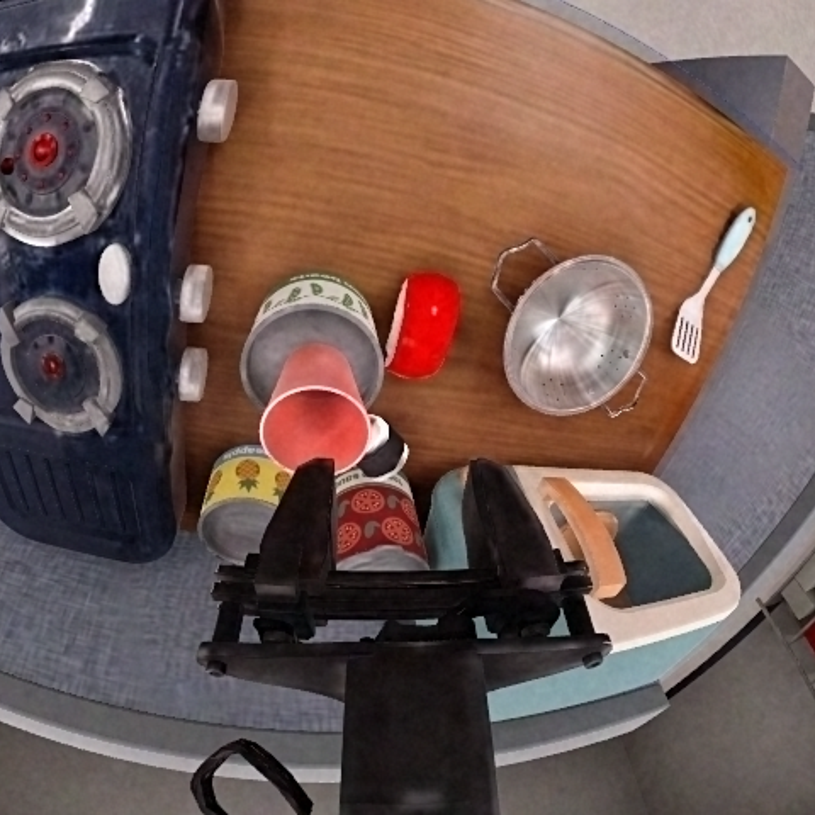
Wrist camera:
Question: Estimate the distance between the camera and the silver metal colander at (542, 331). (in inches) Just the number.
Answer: 10.1

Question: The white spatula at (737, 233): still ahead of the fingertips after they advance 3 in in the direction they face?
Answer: Yep.

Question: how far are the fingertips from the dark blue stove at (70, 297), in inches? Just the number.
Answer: 6.9

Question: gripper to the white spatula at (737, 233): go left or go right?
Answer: right

